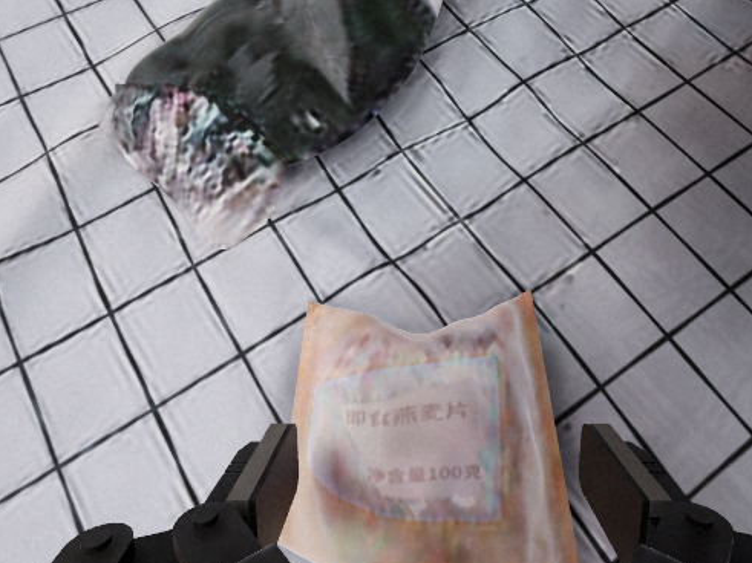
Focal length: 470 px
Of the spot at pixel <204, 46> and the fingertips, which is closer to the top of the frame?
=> the spot at pixel <204, 46>
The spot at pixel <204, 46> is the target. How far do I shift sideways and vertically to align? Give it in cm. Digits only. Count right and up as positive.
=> (-10.8, 14.5)
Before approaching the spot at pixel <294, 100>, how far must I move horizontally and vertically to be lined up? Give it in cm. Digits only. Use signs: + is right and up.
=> (-6.1, 11.7)
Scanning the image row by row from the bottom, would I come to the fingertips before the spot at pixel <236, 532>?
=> no
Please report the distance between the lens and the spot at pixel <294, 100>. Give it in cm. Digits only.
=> 21.4
